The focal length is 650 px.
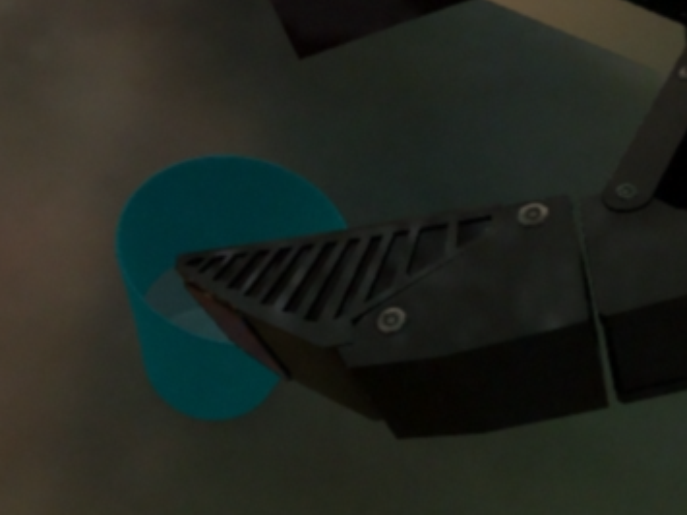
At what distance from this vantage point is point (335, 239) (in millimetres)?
121

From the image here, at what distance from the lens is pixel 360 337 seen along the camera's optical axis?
10.6cm

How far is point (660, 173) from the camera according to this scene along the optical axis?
0.106m

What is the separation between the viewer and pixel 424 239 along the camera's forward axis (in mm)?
116

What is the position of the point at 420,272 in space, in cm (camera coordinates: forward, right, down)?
(11.0, 1.2, 0.2)

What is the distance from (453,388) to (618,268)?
2.9cm

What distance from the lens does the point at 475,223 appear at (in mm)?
114

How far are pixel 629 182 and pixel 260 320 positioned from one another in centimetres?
6.1

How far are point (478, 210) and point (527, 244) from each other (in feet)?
0.037

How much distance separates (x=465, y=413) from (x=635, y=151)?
0.048 m

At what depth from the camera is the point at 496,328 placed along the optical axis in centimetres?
9.9

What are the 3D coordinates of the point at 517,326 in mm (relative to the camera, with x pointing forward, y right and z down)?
(98, 24, 10)

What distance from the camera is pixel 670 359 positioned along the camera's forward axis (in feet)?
0.343

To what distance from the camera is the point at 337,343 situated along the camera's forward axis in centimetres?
10.6

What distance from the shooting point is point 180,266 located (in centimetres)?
13.1

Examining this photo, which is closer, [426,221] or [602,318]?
[602,318]

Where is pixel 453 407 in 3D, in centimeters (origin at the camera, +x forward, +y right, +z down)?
(11.0, 1.7, 2.4)

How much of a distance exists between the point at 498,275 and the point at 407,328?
0.051 ft
